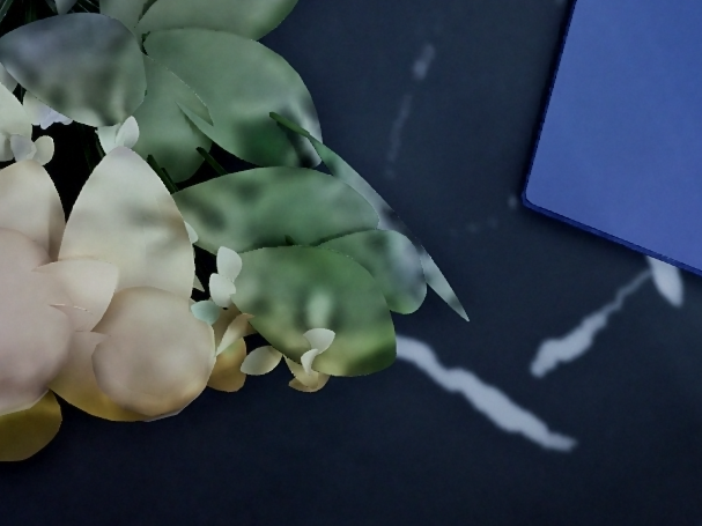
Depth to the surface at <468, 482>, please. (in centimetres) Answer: About 78.1cm
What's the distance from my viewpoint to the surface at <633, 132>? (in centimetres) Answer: About 82.7cm
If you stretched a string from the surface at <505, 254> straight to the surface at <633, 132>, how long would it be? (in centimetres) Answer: About 6.1cm
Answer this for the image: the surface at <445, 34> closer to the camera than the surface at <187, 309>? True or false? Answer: False
